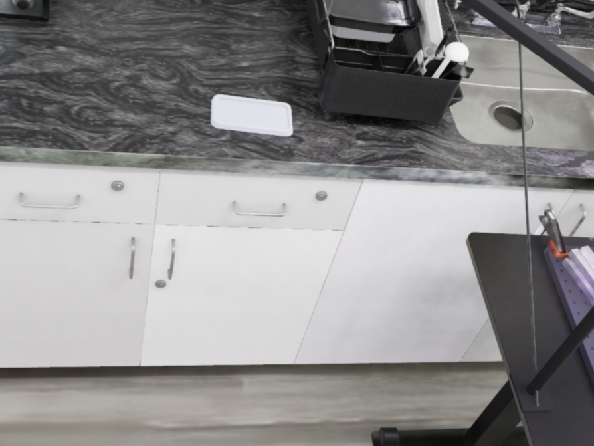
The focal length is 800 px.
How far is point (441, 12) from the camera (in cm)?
172.2
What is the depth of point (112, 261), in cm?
169.7
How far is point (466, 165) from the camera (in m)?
1.64
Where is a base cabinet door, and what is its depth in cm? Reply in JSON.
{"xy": [202, 318], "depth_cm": 190.9}
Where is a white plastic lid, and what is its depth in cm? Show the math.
Position in the image: (224, 115)
Edges: (211, 110), (291, 119)
Apparent span = sqrt((291 - 211)^2 + (119 - 110)^2) = 81 px
Physical span ≈ 15.8 cm
Depth = focal length * physical span / apparent span = 800 * 15.8 / 81 = 156.0 cm
